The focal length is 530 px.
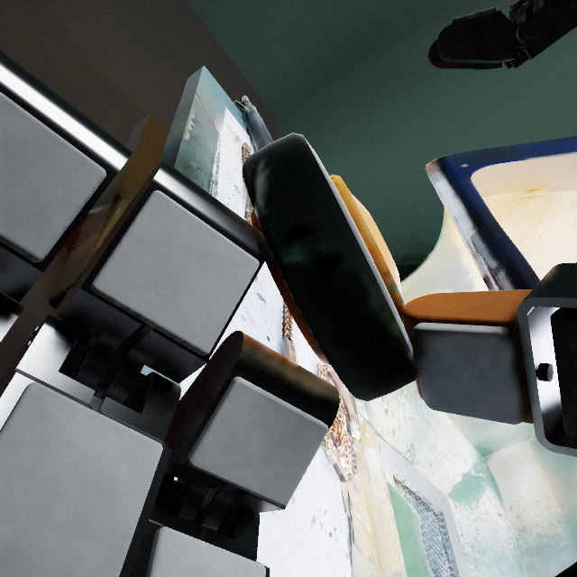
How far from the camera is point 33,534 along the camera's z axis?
0.077 meters

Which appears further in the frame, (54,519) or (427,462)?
(427,462)

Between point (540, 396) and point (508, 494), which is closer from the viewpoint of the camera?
point (540, 396)

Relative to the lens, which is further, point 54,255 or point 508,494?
point 508,494

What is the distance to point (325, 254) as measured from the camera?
109mm

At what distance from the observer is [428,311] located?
0.412 feet

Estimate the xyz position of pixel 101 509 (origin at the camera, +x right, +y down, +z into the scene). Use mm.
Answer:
(-30, 35, 85)

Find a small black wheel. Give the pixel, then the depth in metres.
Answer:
[327,291], 0.109 metres

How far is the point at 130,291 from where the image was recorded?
0.099m

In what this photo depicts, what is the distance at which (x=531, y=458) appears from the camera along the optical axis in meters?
0.682

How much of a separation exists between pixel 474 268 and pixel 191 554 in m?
0.461

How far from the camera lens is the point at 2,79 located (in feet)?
0.286

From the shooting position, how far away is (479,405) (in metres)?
0.119

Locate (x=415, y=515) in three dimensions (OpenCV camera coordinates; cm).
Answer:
(10.8, 19.4, 45.2)

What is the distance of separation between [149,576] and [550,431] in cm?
8.8

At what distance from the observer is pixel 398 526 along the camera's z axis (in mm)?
427

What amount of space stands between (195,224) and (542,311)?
7.5cm

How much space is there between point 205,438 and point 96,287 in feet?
0.127
